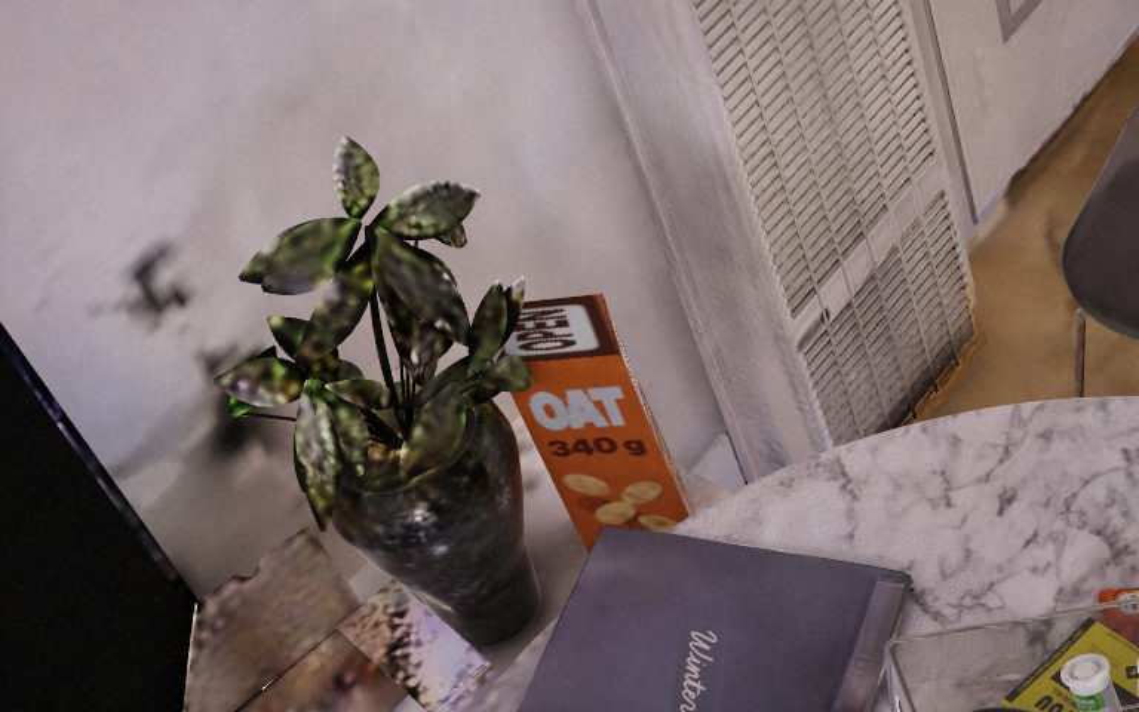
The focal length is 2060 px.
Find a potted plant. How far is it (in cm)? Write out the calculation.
Pixel: (426, 494)
Edge pixels: (321, 530), (504, 290)
Span in the image = √((504 - 321)² + (530 - 290)²) = 302 px
Physical span ≈ 25.4 cm
Distance = focal length × physical span / span in the image = 2060 × 25.4 / 302 = 173.3 cm
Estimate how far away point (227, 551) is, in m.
2.137
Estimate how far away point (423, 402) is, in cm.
172.9
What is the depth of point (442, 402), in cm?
173.6
